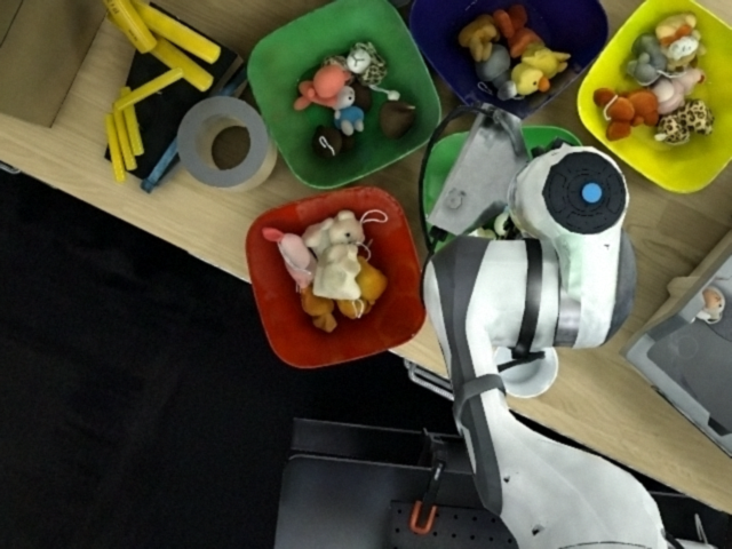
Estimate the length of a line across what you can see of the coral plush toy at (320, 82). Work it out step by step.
Physical size ≈ 4.3 cm
Opposite edges: (319, 70), (323, 104)
Size in the image = sqrt((323 - 319)^2 + (104 - 70)^2) = 34 px
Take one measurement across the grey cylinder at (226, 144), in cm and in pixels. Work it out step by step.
Physical size ≈ 10.0 cm
Opposite edges: (194, 177), (258, 113)
Size in the image = sqrt((258 - 194)^2 + (177 - 113)^2) = 91 px
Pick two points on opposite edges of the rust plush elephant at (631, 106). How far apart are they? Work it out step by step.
Physical size ≈ 6.6 cm
Opposite edges: (604, 116), (657, 98)
Size in the image = sqrt((657 - 604)^2 + (116 - 98)^2) = 56 px
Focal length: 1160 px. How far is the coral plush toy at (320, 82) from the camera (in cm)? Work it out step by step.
Depth = focal length * physical size / size in the image = 1160 * 4.3 / 34 = 146.7 cm
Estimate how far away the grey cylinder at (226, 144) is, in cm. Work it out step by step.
Depth = focal length * physical size / size in the image = 1160 * 10.0 / 91 = 127.5 cm
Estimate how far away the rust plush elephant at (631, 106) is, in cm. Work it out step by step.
Depth = focal length * physical size / size in the image = 1160 * 6.6 / 56 = 136.7 cm
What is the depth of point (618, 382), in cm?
144.8
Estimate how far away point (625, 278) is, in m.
1.009
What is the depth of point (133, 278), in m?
2.314
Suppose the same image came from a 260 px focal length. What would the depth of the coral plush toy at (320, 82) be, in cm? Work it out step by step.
Depth = focal length * physical size / size in the image = 260 * 4.3 / 34 = 32.9 cm
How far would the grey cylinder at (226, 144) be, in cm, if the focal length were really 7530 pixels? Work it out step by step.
Depth = focal length * physical size / size in the image = 7530 * 10.0 / 91 = 827.5 cm
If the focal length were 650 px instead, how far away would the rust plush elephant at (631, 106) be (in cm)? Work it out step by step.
Depth = focal length * physical size / size in the image = 650 * 6.6 / 56 = 76.6 cm
